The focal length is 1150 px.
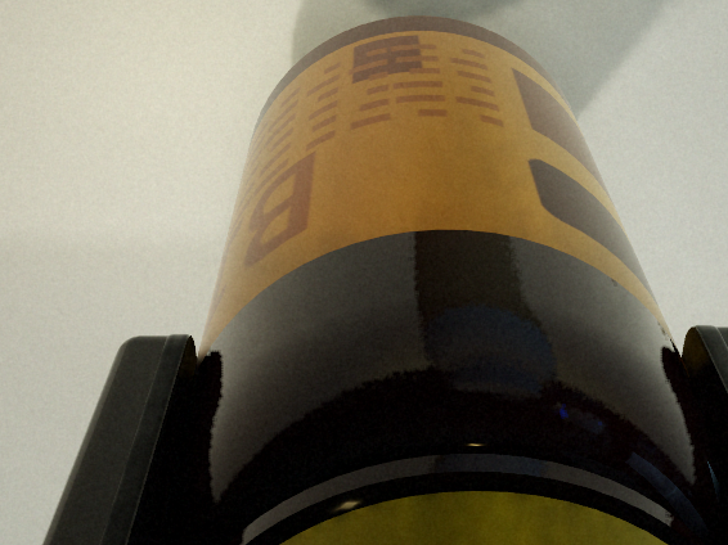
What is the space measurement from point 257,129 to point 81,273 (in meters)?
0.065

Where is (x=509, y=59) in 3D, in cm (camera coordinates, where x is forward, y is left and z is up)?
(14.2, -1.8, 2.6)

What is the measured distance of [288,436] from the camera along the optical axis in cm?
7.9

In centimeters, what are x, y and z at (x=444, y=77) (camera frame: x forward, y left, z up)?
(12.8, -0.9, 2.2)

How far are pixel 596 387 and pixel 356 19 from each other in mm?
113

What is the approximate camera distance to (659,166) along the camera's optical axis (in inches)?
7.56

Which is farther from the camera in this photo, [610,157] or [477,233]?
[610,157]

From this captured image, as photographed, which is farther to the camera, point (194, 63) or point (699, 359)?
point (194, 63)

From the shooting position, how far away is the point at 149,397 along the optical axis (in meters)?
0.092

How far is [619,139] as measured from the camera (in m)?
0.190

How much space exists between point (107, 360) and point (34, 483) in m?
0.032

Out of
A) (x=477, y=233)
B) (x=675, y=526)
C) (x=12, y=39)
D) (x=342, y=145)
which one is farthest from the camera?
(x=12, y=39)

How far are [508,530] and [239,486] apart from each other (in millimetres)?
21

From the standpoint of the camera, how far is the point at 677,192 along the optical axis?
19.4 cm

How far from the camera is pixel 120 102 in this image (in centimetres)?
18.7

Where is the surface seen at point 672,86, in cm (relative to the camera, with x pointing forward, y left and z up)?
(18.6, -5.0, 3.0)

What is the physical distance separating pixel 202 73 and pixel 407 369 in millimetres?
116

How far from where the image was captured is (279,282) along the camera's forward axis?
0.097 m

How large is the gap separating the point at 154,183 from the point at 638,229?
0.082m

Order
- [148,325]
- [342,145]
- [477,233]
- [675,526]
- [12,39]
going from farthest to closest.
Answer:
[148,325] > [12,39] > [342,145] > [477,233] > [675,526]

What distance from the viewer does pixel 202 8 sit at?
7.08 inches

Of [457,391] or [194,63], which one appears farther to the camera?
[194,63]

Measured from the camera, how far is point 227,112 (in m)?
0.188
